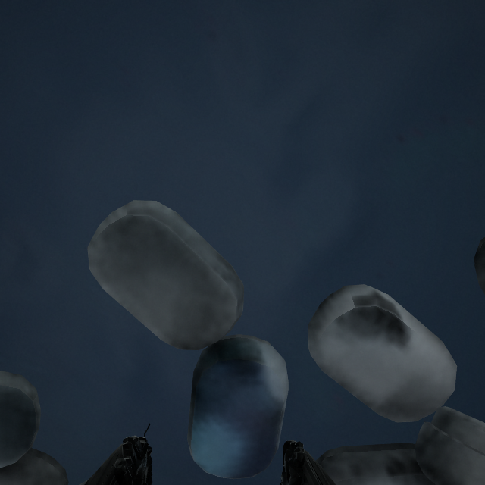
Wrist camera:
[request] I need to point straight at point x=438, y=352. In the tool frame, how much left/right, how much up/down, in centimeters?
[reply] right: 4.4 cm, then up: 2.1 cm
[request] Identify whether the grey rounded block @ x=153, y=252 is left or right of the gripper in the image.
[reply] left
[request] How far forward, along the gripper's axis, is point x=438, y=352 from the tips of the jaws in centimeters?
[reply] 0.8 cm
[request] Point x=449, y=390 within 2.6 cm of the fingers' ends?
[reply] no
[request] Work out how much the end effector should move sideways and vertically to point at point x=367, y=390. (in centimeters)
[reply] right: 3.1 cm, then up: 1.3 cm
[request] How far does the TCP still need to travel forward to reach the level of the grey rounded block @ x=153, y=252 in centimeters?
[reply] 0.9 cm
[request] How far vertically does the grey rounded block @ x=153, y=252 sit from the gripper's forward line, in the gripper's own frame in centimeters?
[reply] up: 4.2 cm
